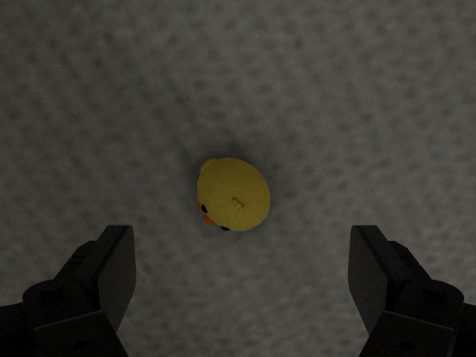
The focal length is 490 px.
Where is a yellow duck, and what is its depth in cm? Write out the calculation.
Location: (244, 196)
Edge pixels: (233, 157), (233, 230)
Size in pixels = 230 - 157 = 73 px
Actual size ≈ 3.1 cm
Distance from the camera = focal length · actual size / size in pixels = 490 · 3.1 / 73 = 20.8 cm
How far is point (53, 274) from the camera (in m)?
0.250
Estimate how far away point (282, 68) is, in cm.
21.9
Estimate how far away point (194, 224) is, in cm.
24.1
